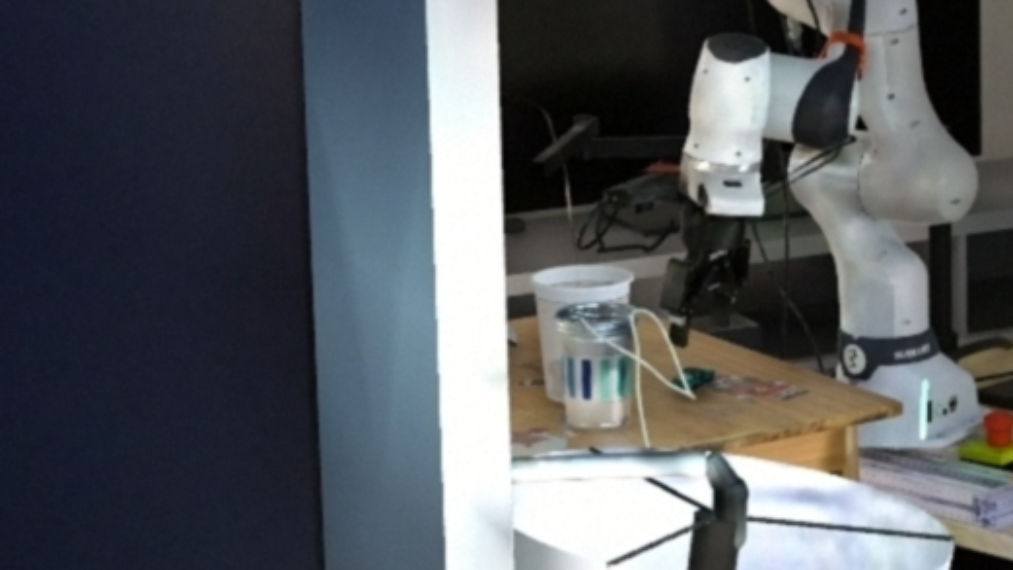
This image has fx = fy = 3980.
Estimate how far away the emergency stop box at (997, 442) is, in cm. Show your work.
Actual size ≈ 7.1 cm
Opposite edges: (991, 467), (1005, 412)
Size in pixels = √((1005 - 991)² + (467 - 412)²) = 57 px
Distance = focal length × actual size / size in pixels = 3980 × 7.1 / 57 = 495.8 cm
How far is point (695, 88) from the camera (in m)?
4.385
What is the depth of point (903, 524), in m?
3.018
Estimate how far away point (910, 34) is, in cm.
488.0
